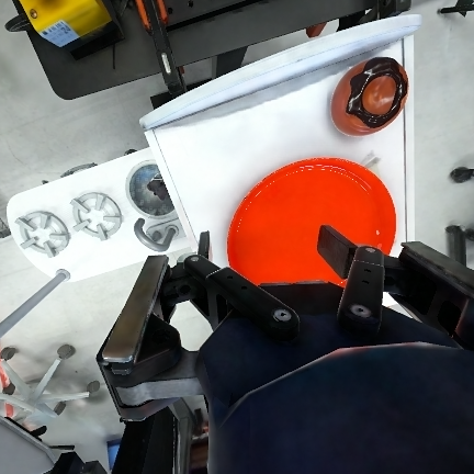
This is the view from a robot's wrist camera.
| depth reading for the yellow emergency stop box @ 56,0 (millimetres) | 217 |
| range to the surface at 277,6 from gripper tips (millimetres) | 296 |
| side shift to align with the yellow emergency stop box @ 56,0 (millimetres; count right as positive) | -192 |
